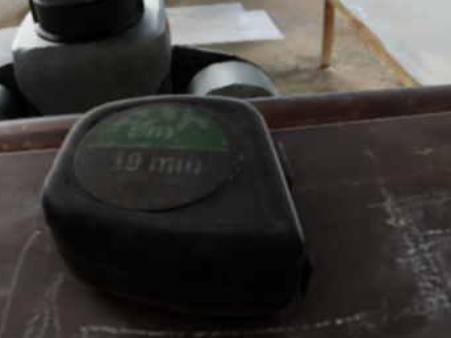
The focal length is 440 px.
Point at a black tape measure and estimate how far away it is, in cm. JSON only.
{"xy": [178, 172], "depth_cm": 12.4}
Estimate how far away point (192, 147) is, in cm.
13.3
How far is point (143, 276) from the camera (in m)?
0.117
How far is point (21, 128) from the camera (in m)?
0.219
